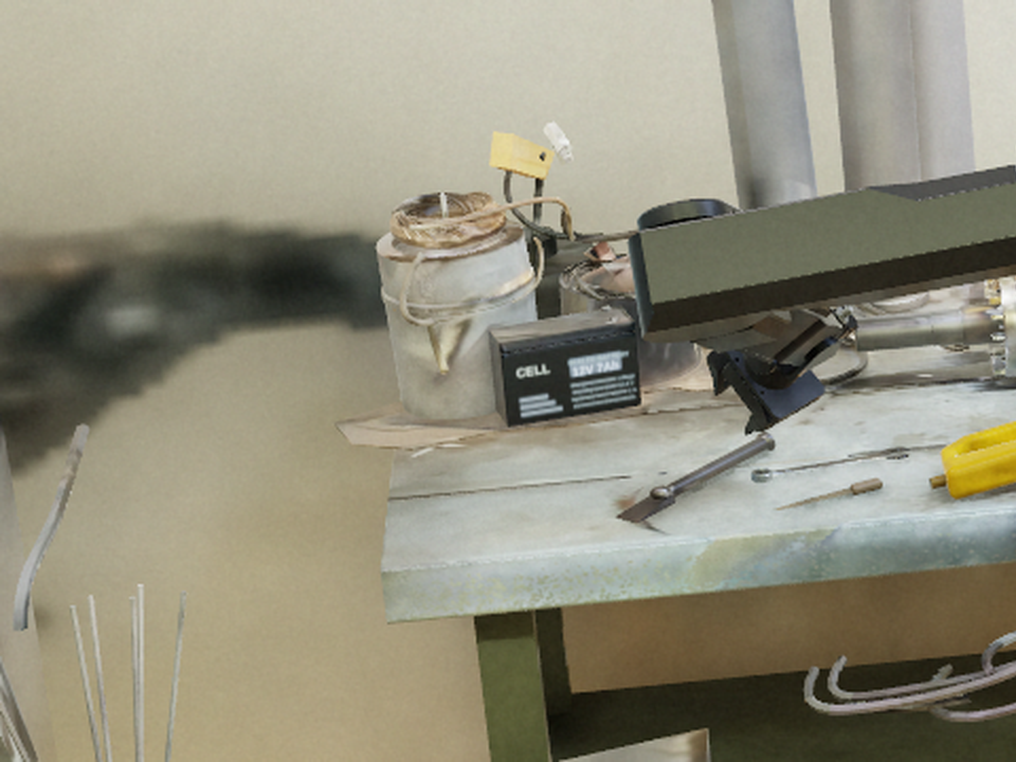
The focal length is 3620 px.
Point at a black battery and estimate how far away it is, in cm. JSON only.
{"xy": [549, 360], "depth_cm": 388.6}
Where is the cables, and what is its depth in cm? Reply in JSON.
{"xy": [936, 684], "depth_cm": 359.2}
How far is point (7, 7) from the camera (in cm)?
444.8
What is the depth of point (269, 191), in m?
4.537
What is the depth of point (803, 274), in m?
3.032
